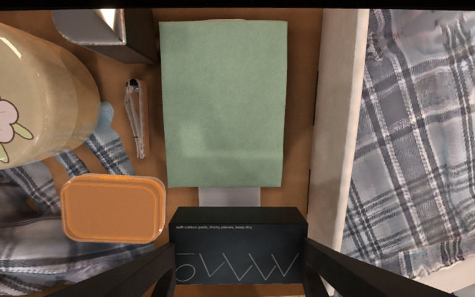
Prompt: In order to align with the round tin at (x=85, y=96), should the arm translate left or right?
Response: left

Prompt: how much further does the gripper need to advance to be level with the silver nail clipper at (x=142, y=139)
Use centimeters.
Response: 3.5 cm

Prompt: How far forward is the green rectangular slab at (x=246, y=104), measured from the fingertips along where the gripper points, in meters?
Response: 0.024 m

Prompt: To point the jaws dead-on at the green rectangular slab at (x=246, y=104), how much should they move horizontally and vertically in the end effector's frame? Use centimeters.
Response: 0.5 cm right, 7.6 cm up

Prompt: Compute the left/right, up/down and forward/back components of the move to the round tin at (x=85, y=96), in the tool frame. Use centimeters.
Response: 9.1 cm left, 8.1 cm up, 2.7 cm forward

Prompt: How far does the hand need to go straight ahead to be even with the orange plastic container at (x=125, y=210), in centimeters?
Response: 2.4 cm

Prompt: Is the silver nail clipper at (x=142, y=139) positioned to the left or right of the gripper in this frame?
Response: left

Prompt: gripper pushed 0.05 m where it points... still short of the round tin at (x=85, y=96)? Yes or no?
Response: no

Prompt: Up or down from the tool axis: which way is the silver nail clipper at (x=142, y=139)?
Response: up

